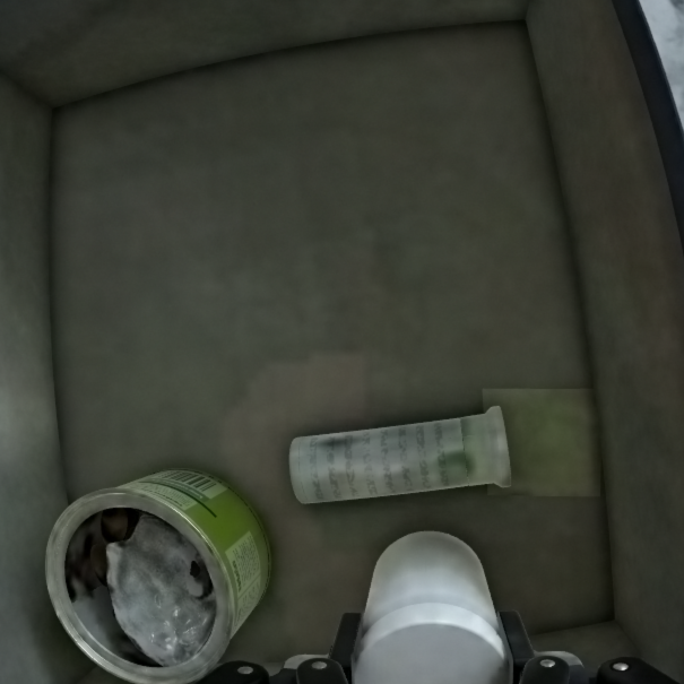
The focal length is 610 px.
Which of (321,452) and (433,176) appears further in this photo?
(433,176)

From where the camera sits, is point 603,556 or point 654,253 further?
point 603,556

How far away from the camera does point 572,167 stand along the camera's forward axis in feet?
0.789

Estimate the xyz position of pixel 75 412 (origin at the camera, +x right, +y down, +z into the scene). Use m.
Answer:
(-0.136, 0.036, 0.291)

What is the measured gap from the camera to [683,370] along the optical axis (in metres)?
0.167

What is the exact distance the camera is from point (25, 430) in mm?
266

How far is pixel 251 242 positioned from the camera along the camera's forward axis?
0.922 feet

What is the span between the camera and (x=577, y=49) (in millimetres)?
204

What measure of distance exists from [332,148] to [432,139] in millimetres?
47

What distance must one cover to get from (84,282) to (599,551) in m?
0.281

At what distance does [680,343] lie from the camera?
6.59 inches

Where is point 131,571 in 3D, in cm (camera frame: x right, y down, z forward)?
(-8.9, 9.5, 23.4)

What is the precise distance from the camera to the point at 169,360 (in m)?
0.285

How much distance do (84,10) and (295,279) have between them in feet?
0.511

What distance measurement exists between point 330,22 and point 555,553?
26.8 centimetres

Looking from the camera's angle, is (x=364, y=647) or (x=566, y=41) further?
(x=566, y=41)

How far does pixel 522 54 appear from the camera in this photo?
266 millimetres
